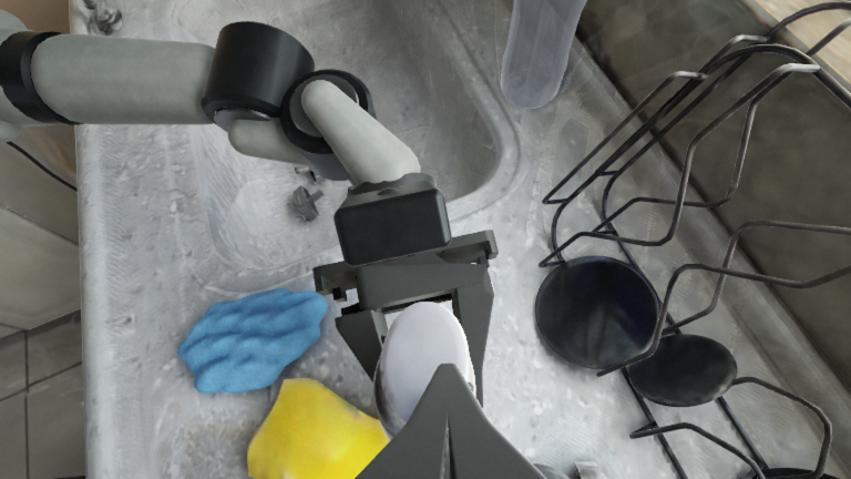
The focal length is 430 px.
The gripper is lined up with the translucent plastic bottle seen at (x=554, y=23) once it moves 9 centimetres to the right and 10 centimetres up.
In camera coordinates, the blue cloth seen at (x=250, y=328) has a depth of 35 centimetres.
For alignment with the spot at (x=474, y=297), the direction of travel is right.
The planar move that aligns the end effector with the black wire rack seen at (x=818, y=73) is 19 centimetres to the right and 7 centimetres up.
In the photo, the small black burner cap seen at (x=690, y=364) is found to the right of the gripper.
The fingertips would draw even with the translucent plastic bottle seen at (x=554, y=23) after a forward move of 31 centimetres.
Taken left-right from the claw, the spot at (x=750, y=210) is located 24 centimetres to the right.
The black wire rack seen at (x=818, y=73) lies ahead of the gripper tips, along the gripper axis, by 16 centimetres.
